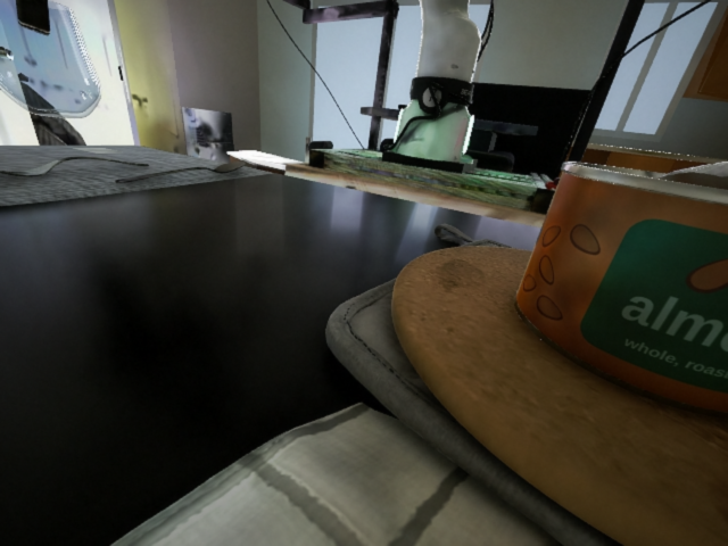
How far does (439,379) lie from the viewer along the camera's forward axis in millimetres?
94

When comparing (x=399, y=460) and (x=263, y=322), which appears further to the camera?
(x=263, y=322)

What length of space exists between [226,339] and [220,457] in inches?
2.08

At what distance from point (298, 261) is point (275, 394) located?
11.3 centimetres

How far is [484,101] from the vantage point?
0.934 meters

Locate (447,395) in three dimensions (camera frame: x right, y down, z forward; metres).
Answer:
(0.025, 0.036, 0.091)

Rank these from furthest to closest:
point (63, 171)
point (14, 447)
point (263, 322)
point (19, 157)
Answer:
point (19, 157), point (63, 171), point (263, 322), point (14, 447)

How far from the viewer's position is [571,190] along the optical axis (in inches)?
4.23

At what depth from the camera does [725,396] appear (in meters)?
0.088

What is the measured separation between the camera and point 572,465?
0.234 ft

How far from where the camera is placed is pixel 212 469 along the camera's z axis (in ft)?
0.270

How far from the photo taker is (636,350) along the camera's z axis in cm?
9.3

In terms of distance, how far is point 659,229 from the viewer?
8.3 cm

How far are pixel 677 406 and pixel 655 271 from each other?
4.3cm

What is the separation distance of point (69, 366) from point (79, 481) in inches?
1.91

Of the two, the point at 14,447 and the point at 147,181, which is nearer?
the point at 14,447

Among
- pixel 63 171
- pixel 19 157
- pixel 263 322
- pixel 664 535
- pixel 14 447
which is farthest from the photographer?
pixel 19 157

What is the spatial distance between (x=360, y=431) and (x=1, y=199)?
33.4 cm

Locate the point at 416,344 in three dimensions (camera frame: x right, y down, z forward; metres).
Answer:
(0.018, 0.025, 0.106)

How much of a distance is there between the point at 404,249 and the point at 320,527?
0.670 ft

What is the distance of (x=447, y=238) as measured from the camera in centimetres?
27.9

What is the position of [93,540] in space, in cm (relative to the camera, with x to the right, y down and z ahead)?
(-5.8, 5.8, 6.6)
